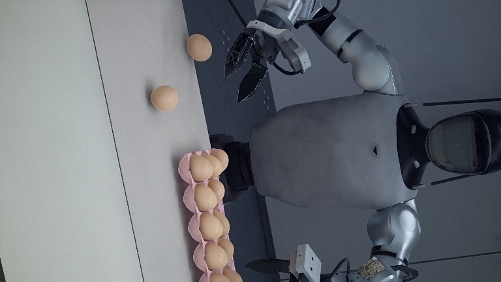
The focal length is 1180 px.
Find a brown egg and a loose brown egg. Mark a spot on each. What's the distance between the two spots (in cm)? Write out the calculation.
Brown egg: at (216, 254), depth ~ 183.3 cm
Loose brown egg: at (201, 51), depth ~ 196.1 cm
Difference across the image ~ 32.5 cm
Depth difference = 196.1 - 183.3 = 12.8 cm
Straight-line distance = sqrt(difference across the image**2 + depth difference**2) = sqrt(32.5**2 + 12.8**2) = 34.9 cm
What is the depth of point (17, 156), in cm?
137.9
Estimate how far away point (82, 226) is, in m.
1.509
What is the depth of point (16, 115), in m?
1.392
